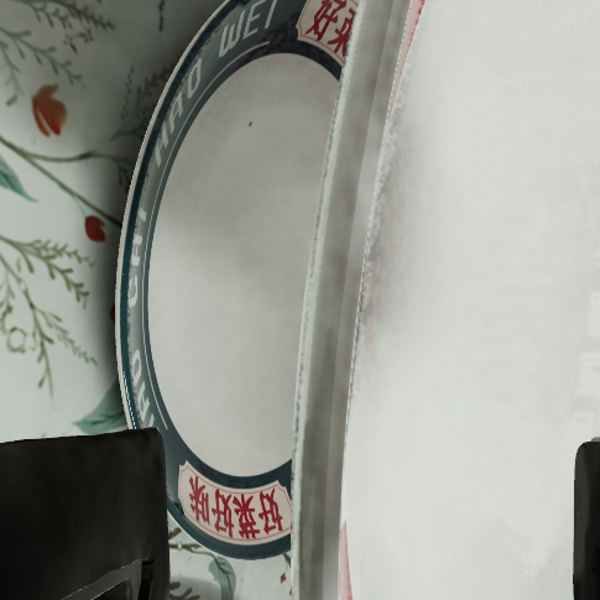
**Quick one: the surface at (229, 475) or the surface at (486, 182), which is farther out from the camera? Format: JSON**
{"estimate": "surface at (229, 475)"}

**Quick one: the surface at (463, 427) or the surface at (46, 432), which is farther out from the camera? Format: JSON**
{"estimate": "surface at (46, 432)"}

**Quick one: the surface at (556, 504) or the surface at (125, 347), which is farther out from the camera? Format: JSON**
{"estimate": "surface at (125, 347)"}

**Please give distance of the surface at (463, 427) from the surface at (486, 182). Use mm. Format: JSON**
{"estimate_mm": 31}

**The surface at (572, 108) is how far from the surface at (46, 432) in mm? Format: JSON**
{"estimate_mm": 155}

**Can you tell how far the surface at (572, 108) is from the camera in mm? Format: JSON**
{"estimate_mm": 150}

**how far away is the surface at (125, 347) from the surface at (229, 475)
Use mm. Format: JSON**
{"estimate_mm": 81}

